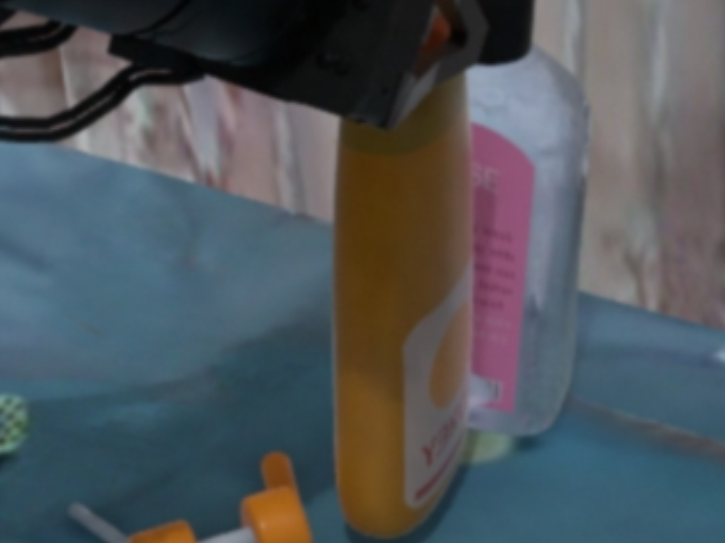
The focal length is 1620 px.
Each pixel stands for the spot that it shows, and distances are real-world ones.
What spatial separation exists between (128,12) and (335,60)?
0.230 ft

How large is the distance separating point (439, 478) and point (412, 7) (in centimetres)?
23.5

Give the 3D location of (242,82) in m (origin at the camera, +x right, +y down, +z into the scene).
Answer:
(-0.036, -0.057, 0.484)

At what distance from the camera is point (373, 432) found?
59.8 centimetres

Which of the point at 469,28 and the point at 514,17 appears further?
the point at 514,17

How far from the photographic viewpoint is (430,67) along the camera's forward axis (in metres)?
0.512

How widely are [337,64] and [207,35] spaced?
0.040 meters

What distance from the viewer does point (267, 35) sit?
1.490 feet

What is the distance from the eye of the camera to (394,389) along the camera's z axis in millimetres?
587

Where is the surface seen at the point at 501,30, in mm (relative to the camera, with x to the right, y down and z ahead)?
(51, -89, 602)

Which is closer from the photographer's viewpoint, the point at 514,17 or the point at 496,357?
the point at 514,17

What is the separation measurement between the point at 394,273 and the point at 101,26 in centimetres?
17.7

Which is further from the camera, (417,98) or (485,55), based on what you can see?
(485,55)

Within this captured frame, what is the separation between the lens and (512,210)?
24.79 inches

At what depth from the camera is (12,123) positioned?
42.9 cm

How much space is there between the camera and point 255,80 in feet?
1.554

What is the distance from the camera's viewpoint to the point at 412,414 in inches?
23.51
